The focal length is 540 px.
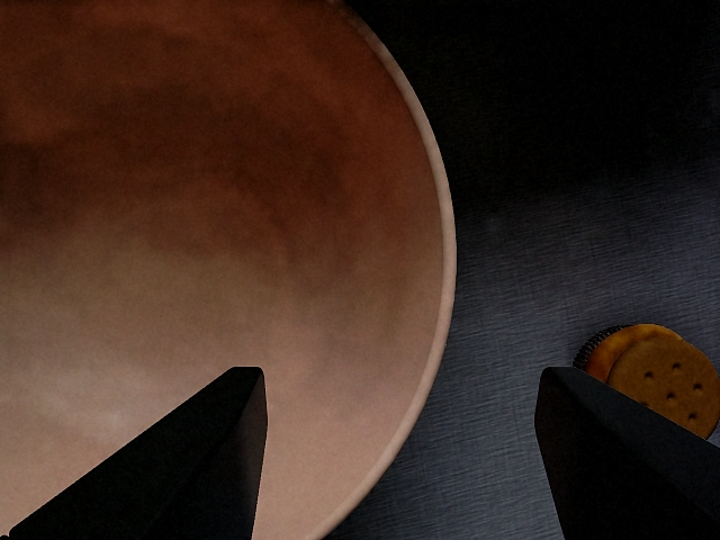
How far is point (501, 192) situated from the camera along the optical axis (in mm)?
194

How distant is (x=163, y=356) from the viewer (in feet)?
0.574

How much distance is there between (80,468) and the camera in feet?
0.486

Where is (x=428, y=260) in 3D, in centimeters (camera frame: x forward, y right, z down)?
(12.2, 1.6, -0.2)

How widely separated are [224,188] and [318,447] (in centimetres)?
9.0

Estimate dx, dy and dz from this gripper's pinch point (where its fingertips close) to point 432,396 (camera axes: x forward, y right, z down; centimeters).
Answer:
(11.4, 2.0, 2.6)

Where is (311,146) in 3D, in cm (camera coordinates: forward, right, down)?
(16.4, -1.5, -3.8)

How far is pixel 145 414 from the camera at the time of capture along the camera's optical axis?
166 millimetres

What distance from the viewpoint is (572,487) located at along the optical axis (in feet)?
0.202

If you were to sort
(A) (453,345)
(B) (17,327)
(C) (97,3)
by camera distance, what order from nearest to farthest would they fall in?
(C) (97,3) → (B) (17,327) → (A) (453,345)

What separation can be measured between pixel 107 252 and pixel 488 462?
0.487 ft

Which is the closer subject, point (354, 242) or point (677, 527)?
point (677, 527)

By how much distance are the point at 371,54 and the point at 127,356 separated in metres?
0.122

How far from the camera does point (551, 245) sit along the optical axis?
19.5 centimetres

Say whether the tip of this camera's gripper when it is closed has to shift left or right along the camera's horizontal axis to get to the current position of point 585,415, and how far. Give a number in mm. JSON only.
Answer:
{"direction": "right", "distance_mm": 19}

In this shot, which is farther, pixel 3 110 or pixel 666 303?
pixel 666 303

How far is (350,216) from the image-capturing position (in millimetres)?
163

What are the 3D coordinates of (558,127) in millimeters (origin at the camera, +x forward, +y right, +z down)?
(197, 73, -52)

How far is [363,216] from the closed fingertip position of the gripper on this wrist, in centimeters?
8.9

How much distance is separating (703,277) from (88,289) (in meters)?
0.217

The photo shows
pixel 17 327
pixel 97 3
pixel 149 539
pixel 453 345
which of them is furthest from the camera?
pixel 453 345

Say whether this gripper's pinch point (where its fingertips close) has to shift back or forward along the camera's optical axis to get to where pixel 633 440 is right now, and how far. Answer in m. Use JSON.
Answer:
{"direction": "back", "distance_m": 0.023}

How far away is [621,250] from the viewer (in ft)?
0.645

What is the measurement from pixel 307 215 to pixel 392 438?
84mm

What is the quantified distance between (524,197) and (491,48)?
2.21 inches

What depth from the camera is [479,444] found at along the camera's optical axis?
189 mm

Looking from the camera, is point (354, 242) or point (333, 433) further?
point (354, 242)
